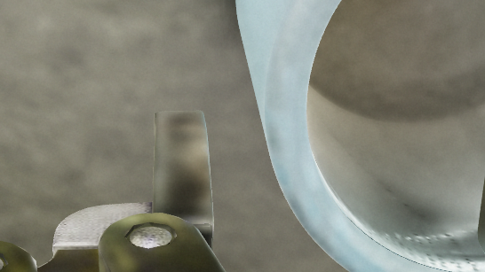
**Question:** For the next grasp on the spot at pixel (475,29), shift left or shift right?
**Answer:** Right

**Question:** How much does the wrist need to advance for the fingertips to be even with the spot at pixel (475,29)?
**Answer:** About 95mm

